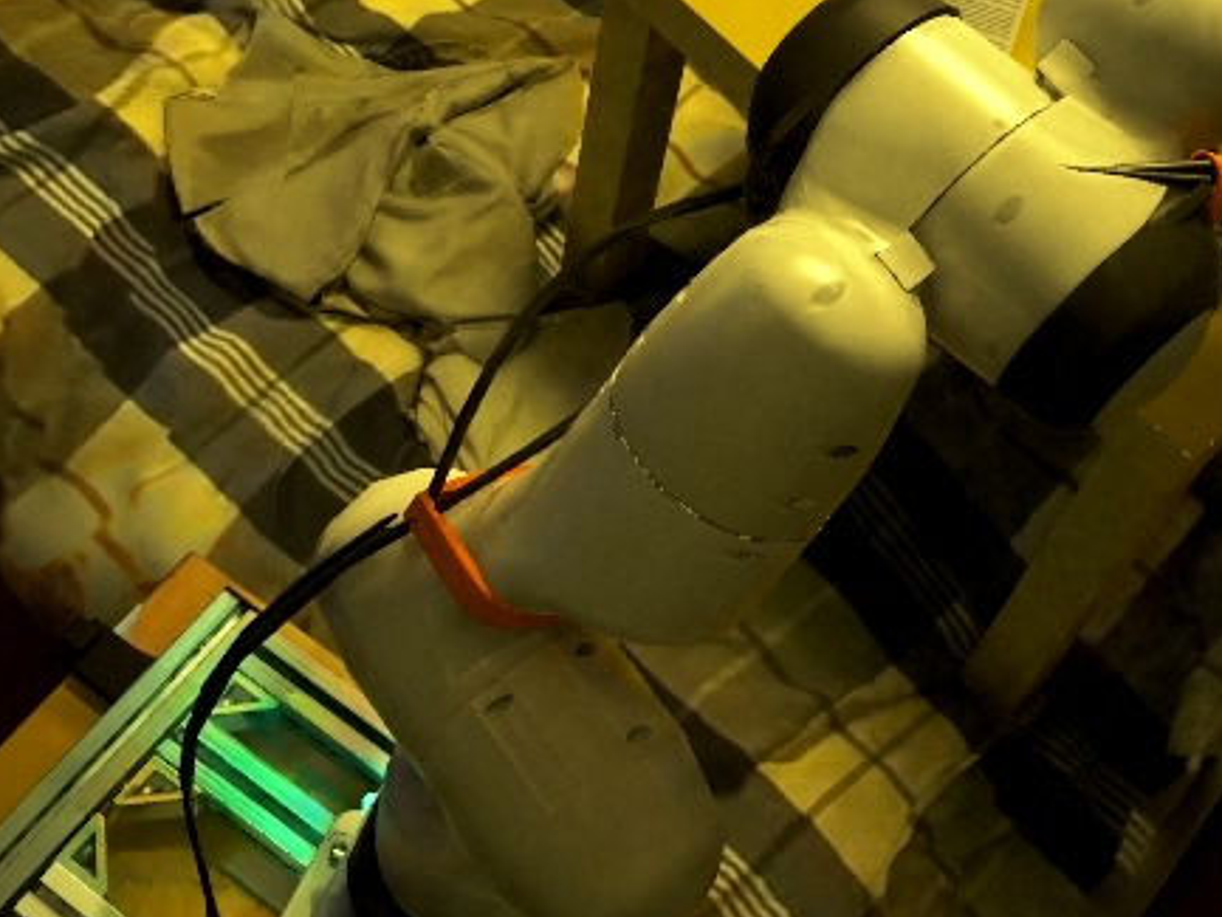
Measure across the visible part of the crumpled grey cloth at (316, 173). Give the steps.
Real size ≈ 32.1 cm
Edge pixels: (166, 148), (527, 209)
Apparent size = √((527 - 166)² + (209 - 148)²) = 366 px
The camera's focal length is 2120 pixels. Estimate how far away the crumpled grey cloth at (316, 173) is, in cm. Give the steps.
Distance = focal length · real size / apparent size = 2120 · 32.1 / 366 = 185.9 cm
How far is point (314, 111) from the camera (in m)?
1.863
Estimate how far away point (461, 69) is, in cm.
187.1
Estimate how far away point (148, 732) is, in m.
1.335
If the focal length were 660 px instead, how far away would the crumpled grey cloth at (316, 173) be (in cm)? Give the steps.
Distance = focal length · real size / apparent size = 660 · 32.1 / 366 = 57.9 cm
